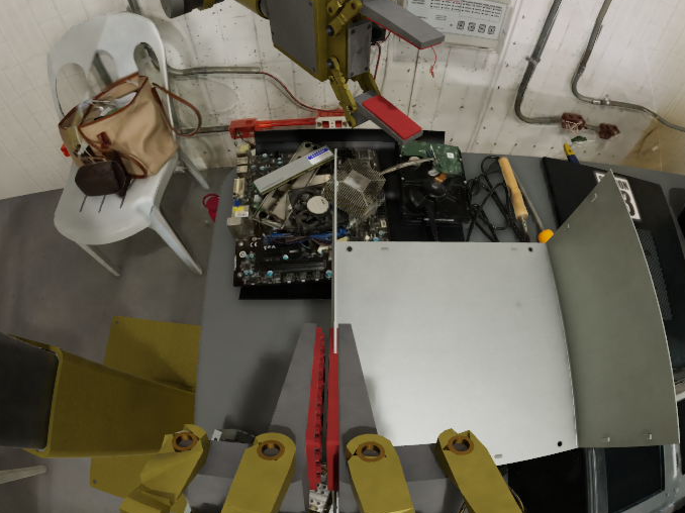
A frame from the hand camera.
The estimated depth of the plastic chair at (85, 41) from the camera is 0.775 m.
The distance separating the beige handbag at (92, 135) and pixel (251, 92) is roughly 0.551 m.
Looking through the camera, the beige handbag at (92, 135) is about 0.827 m away.
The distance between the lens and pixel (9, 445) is 0.235 m.
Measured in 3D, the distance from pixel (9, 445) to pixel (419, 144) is 0.685 m.
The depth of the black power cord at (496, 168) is 0.551 m.
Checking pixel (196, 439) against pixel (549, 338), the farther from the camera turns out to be pixel (549, 338).
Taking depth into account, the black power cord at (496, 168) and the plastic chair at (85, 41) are 1.164 m apart.
